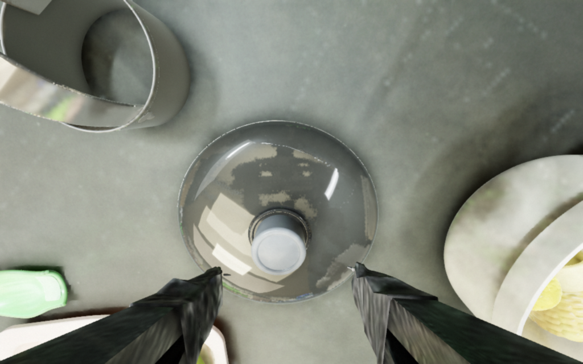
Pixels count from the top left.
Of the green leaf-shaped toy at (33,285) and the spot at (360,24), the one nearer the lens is the spot at (360,24).
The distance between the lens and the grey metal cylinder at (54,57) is 3.8 inches.
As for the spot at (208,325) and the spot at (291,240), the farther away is the spot at (291,240).
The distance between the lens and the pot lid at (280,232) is 4.1 inches.
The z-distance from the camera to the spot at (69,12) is 3.7 inches.
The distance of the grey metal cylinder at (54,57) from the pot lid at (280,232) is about 4.8 inches.
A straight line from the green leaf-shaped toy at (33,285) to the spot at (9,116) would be 4.2 inches long.
